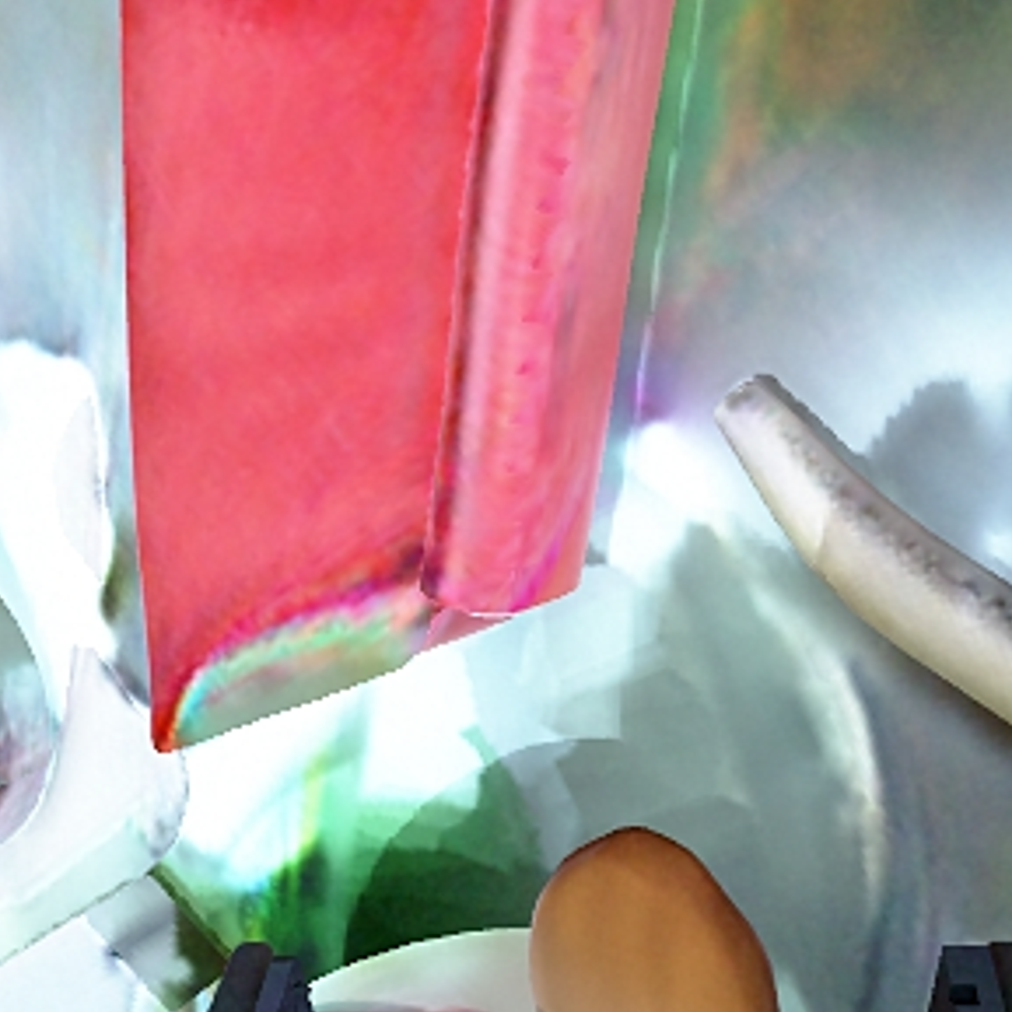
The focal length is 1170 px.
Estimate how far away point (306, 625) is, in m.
0.192
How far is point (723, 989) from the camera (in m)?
0.081
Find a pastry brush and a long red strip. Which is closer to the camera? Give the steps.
Pastry brush: at (646, 936), depth ≈ 7.9 cm
Long red strip: at (453, 218), depth ≈ 17.1 cm
Depths: 7.9 < 17.1
Closer to the camera: pastry brush
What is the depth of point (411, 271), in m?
0.175
